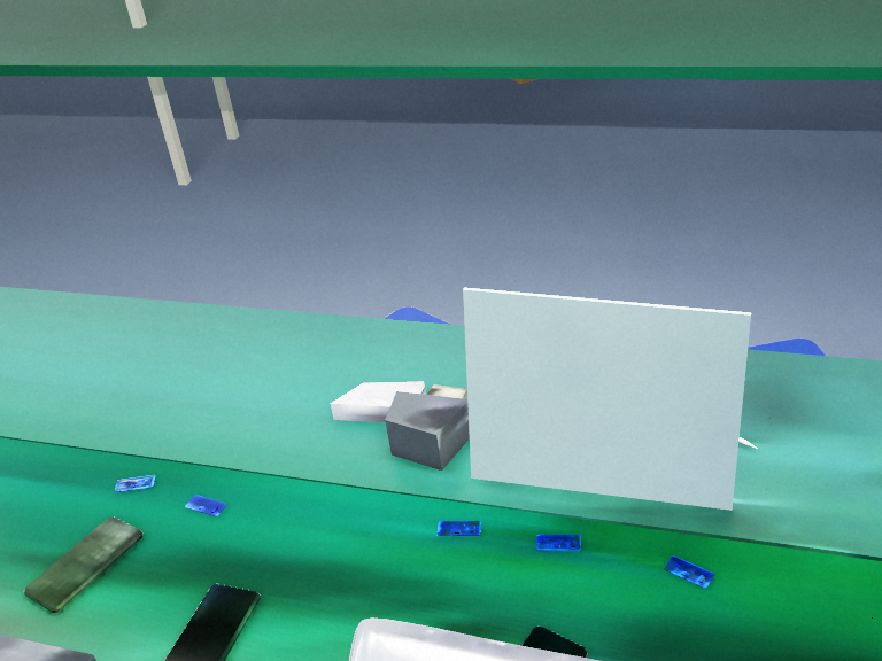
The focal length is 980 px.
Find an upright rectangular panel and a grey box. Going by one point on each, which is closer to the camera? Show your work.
Upright rectangular panel: at (616, 412), depth: about 138.1 cm
Grey box: at (411, 434), depth: about 156.9 cm
Depths: 138.1 < 156.9
Closer to the camera: upright rectangular panel
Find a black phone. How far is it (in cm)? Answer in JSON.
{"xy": [229, 612], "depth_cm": 138.5}
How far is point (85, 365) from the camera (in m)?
1.94
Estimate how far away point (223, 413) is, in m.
1.77
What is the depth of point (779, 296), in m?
3.05
